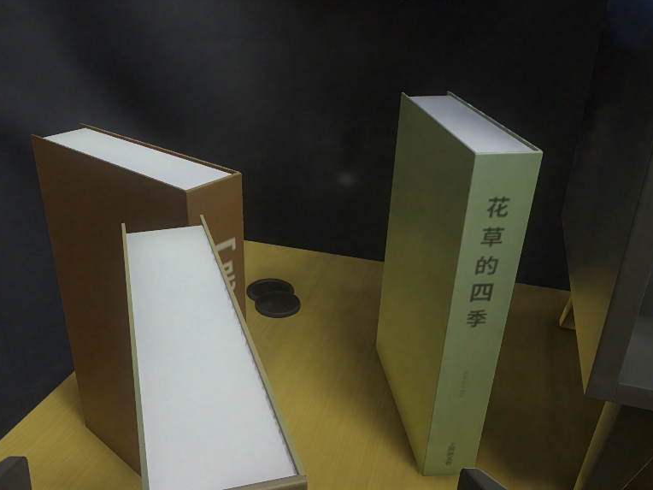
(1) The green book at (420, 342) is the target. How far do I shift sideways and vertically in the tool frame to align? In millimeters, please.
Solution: right 130 mm, down 173 mm
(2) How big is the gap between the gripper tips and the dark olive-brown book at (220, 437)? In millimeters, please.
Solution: about 55 mm
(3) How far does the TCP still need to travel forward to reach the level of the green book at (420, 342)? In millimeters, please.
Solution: about 334 mm
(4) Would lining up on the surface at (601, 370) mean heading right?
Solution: yep
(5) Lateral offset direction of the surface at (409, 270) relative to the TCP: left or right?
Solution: right
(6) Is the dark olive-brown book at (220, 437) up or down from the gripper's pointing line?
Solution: down
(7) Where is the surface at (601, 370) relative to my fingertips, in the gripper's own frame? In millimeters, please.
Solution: right 215 mm, down 134 mm, forward 238 mm
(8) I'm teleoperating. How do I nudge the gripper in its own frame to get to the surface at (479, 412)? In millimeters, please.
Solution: right 168 mm, down 208 mm, forward 292 mm
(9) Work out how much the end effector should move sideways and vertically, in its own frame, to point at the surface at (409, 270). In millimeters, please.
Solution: right 128 mm, down 130 mm
